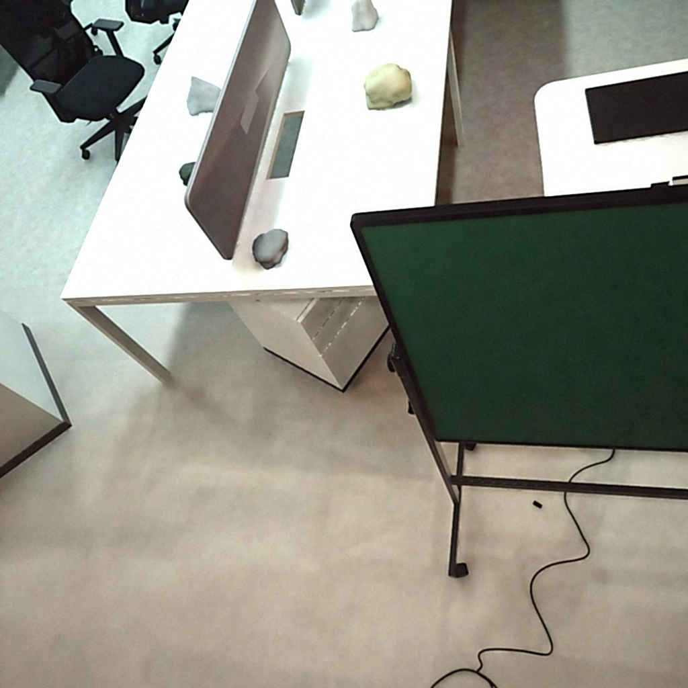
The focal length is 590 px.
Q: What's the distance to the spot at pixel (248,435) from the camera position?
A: 8.4 feet.
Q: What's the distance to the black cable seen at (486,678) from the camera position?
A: 6.2 feet.
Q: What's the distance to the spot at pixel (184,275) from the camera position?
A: 6.9 feet.
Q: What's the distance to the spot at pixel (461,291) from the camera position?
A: 3.4 feet.
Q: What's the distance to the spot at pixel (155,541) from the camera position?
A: 8.0 feet.
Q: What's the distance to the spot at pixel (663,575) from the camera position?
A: 6.2 feet.
